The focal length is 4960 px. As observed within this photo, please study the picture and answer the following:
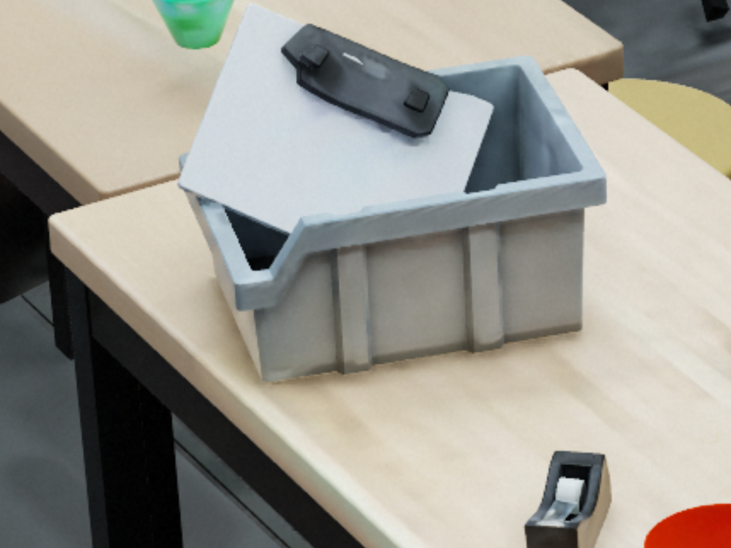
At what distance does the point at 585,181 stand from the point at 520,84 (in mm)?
249

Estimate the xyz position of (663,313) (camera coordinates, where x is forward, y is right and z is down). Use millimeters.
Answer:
(4597, 276, 37)

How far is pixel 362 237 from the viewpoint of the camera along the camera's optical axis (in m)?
4.449

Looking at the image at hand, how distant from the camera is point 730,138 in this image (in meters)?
5.659

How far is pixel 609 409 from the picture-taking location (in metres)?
4.445

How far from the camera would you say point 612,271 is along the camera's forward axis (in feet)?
15.346

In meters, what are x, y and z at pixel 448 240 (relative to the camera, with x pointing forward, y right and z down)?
(4.490, 0.076, -0.030)

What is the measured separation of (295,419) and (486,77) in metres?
0.434

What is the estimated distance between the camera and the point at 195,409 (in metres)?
4.657

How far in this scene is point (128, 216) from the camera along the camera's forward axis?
483.6 cm

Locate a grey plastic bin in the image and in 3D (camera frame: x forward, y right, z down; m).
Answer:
[377, 268], at (4.486, 0.011, -0.005)

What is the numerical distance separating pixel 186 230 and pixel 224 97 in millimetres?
230

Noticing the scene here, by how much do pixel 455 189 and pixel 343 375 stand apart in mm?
247

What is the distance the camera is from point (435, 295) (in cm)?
451.4

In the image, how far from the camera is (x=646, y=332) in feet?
14.985
